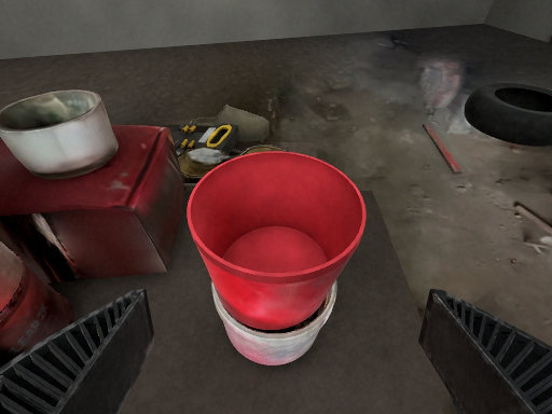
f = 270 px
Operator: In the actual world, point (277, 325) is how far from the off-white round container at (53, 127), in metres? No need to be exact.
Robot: 0.23 metres
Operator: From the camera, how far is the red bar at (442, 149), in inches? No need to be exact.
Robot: 64 inches
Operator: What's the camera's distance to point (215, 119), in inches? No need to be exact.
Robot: 37 inches
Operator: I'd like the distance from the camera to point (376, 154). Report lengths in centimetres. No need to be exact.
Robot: 163 centimetres
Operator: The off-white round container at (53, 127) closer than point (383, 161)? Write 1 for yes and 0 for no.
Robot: 1
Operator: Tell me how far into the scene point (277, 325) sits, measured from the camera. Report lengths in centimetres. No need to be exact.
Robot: 19 centimetres
